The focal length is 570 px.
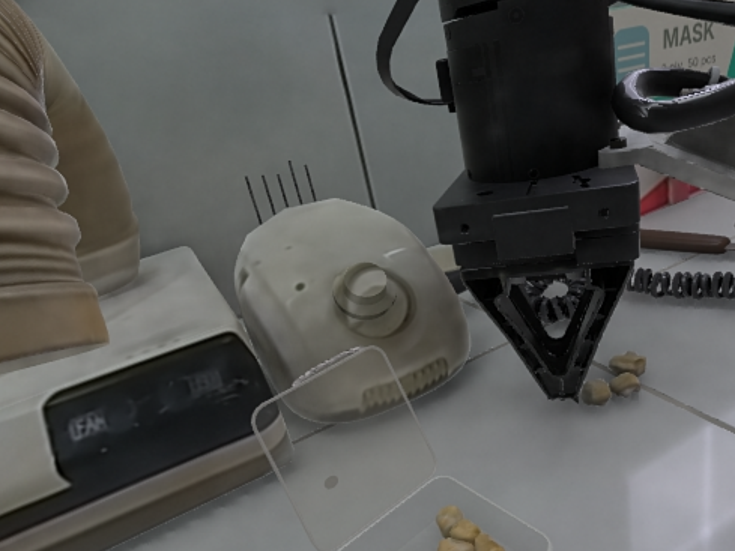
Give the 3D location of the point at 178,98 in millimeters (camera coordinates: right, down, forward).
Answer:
(-125, -118, 405)

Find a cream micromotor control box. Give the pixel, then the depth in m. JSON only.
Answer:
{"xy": [341, 295], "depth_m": 0.273}

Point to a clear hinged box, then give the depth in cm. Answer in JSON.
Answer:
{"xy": [373, 445], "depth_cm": 19.3}

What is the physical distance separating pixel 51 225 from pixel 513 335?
16.6 cm

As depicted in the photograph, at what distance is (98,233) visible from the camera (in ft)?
1.036

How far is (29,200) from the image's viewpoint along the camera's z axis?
15.2 cm

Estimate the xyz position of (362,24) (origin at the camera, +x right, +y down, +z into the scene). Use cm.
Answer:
(-0.1, -18.8, 44.3)

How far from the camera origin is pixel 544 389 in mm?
238

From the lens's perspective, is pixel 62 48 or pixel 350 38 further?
pixel 350 38

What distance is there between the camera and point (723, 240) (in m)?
0.352

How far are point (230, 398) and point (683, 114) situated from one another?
0.199m

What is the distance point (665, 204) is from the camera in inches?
18.36

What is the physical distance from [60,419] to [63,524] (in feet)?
0.131

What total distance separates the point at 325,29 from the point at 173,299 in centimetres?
24.1

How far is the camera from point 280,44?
42.3 centimetres

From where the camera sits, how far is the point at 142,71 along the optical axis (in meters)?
0.394

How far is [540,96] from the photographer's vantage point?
18.0 centimetres

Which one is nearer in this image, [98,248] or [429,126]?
[98,248]

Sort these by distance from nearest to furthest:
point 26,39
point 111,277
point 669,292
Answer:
point 26,39 < point 669,292 < point 111,277
